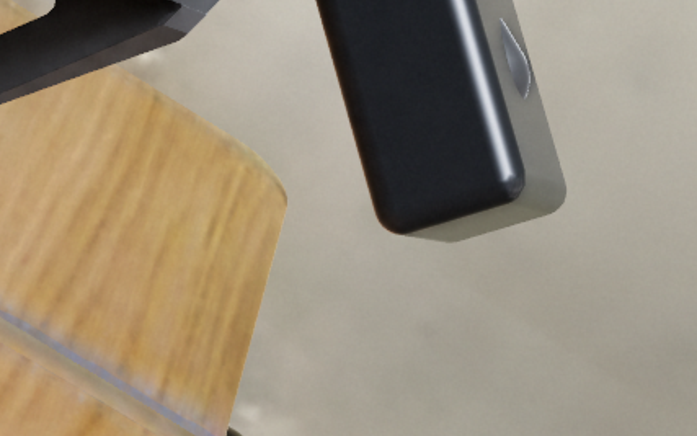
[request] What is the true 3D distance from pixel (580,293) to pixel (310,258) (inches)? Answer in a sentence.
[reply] I'd say 4.4 inches.
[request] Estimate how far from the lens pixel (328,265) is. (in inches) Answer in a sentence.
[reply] Pixel (328,265) sits about 46.9 inches away.
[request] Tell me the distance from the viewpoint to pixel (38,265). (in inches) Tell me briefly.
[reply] 39.5 inches, roughly.
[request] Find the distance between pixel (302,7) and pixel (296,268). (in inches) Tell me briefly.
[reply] About 4.5 inches apart.
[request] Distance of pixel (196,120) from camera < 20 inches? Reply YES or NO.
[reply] NO
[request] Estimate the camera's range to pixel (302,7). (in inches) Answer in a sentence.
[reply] It's 45.1 inches away.
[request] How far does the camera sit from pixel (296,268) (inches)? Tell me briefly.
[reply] Roughly 47.0 inches from the viewpoint.
